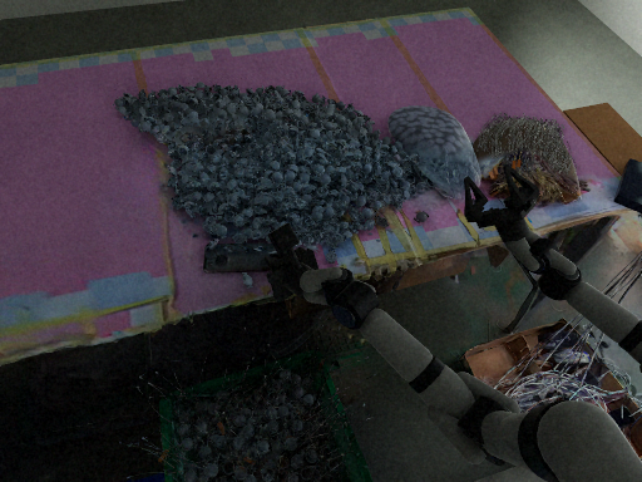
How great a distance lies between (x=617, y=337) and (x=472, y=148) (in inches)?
21.40

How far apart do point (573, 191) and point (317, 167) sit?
0.610 metres

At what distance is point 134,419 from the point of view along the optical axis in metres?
1.471

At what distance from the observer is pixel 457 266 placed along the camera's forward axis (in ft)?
4.683

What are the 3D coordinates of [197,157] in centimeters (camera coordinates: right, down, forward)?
(-28.3, -19.1, 121.7)

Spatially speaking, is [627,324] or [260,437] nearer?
[627,324]

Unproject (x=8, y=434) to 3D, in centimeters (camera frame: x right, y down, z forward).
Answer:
(-90.1, 55.8, 152.9)

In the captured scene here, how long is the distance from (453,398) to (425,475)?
0.831 metres

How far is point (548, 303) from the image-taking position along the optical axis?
191.5 cm

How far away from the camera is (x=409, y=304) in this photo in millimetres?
1876

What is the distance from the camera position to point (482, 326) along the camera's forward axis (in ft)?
6.033

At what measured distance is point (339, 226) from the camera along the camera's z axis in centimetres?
113.8

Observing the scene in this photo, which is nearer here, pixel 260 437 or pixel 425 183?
pixel 260 437

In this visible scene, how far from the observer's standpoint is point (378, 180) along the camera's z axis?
46.72 inches

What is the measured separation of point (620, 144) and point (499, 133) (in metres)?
0.326

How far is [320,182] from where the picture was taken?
1.199 metres

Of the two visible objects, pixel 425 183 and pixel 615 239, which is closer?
pixel 425 183
